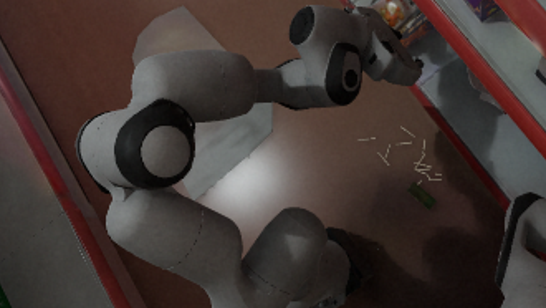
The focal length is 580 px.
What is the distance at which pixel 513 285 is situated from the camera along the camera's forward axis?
833 millimetres

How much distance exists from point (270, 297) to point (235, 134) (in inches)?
29.50

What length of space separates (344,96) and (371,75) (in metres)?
0.093

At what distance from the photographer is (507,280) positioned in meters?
0.866

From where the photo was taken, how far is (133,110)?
80.6 cm

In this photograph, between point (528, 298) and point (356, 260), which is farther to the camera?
point (356, 260)

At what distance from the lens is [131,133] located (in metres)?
0.754

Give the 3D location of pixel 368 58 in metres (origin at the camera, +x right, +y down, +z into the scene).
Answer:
(0.179, -0.179, 1.082)

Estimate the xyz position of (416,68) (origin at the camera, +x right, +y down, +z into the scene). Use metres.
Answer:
(0.274, -0.164, 1.091)

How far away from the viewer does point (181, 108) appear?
2.669ft

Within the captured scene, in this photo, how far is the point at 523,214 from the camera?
3.266 feet

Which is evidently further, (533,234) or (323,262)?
(323,262)

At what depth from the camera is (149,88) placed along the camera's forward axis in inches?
32.73

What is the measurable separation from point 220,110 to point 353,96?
0.273 metres

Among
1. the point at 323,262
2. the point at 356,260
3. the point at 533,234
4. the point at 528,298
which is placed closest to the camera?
the point at 528,298

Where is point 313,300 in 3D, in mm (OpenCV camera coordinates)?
(86, 308, 1213)

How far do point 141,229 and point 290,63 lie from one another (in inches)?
17.77

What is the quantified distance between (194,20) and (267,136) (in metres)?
0.422

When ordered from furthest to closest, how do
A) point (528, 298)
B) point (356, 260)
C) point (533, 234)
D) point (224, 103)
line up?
point (356, 260), point (533, 234), point (224, 103), point (528, 298)

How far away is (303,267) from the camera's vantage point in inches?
37.72

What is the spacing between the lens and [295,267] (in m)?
0.952

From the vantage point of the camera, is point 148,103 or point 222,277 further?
point 222,277

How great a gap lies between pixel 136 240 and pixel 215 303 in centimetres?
20.2
